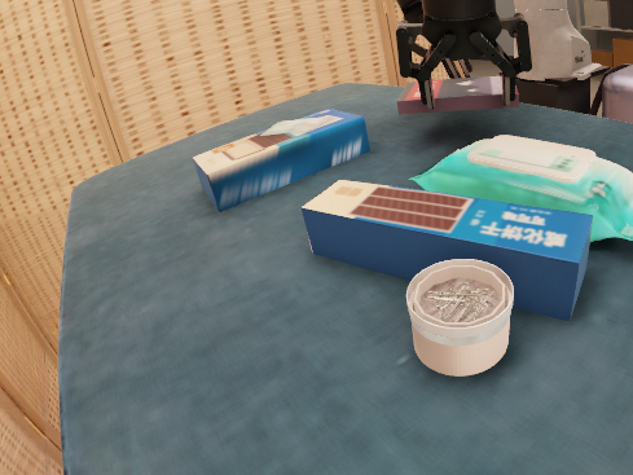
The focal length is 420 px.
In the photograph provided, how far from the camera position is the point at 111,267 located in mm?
419

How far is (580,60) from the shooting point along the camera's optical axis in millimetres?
662

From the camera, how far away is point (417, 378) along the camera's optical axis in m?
0.221

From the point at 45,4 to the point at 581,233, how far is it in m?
1.221

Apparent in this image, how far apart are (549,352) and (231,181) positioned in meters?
0.370

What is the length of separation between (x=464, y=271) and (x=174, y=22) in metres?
1.104

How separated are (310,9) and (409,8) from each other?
75.9 cm

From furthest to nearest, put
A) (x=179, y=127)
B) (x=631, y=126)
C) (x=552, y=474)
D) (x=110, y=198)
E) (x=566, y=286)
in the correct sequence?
(x=179, y=127) > (x=110, y=198) > (x=631, y=126) > (x=566, y=286) > (x=552, y=474)

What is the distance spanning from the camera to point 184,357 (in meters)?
0.277

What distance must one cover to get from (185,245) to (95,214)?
0.849ft

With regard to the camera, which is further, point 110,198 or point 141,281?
point 110,198

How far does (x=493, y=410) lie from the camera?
189mm

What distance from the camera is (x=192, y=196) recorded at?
0.545 meters

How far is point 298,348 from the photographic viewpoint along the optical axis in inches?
10.39

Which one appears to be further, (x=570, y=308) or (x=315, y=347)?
(x=315, y=347)

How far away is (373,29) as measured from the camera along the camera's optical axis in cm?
126.5

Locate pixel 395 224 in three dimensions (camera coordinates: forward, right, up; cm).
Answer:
(28.0, 5.3, 0.9)

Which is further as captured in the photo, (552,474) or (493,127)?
(493,127)

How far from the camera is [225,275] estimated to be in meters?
0.359

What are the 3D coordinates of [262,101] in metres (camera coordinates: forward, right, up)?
(1.219, -0.168, 0.407)

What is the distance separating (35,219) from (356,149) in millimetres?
1005

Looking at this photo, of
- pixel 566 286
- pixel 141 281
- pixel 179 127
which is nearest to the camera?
pixel 566 286

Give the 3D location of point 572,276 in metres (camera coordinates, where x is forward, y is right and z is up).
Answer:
(0.205, 0.143, -0.024)
